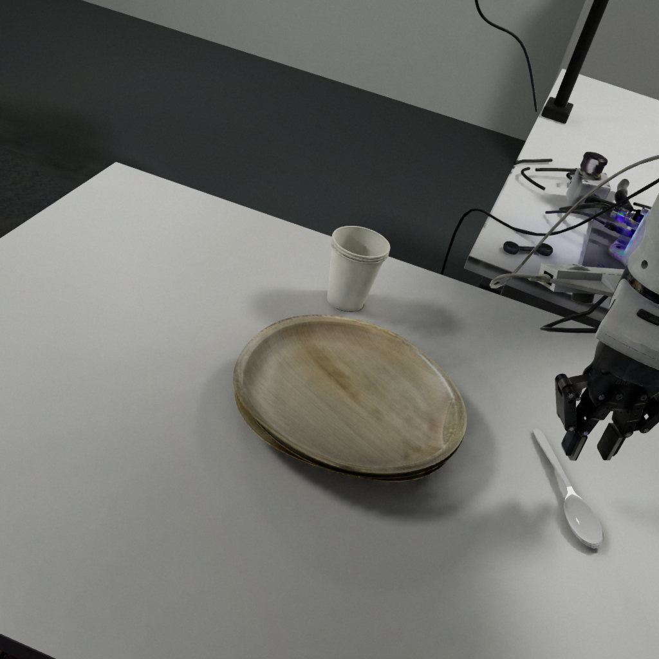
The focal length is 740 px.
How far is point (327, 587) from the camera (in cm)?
67.3
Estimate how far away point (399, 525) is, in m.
0.745
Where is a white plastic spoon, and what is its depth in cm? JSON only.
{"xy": [585, 528], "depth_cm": 79.0}
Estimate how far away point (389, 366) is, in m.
0.907
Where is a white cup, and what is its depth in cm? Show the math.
Location: (351, 267)
Endpoints: (355, 311), (361, 227)
Apparent span = √((361 - 355)² + (311 - 227)²) = 84 px
Physical span ≈ 11.4 cm
Distance from the camera = focal length · physical span / apparent span = 740 · 11.4 / 84 = 100.4 cm
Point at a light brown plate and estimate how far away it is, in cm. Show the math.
Location: (356, 401)
Endpoints: (248, 343), (456, 447)
Apparent span = √((456 - 248)² + (447 - 343)²) = 233 px
Physical span ≈ 26.2 cm
Distance from the camera = focal length · physical span / apparent span = 740 · 26.2 / 233 = 83.2 cm
